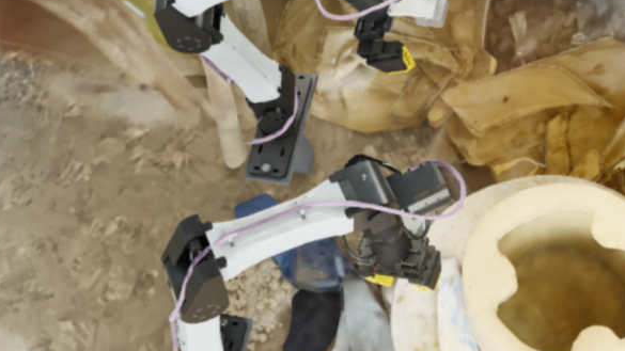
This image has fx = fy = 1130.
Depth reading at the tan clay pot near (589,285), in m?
The z-distance from the camera to the tan clay pot near (589,285) is 1.70 metres.
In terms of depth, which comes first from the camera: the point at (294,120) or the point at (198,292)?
Between the point at (294,120) and the point at (198,292), the lens is nearest to the point at (198,292).
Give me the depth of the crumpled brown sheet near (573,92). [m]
Along the camera's viewing axis, the crumpled brown sheet near (573,92) is 1.99 metres out.
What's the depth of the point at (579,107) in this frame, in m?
The estimated depth of the point at (579,107) from the camera is 1.99 metres.
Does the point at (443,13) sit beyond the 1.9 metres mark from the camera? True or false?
false
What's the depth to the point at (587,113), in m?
The z-distance from the camera to the point at (587,113) is 2.00 metres.
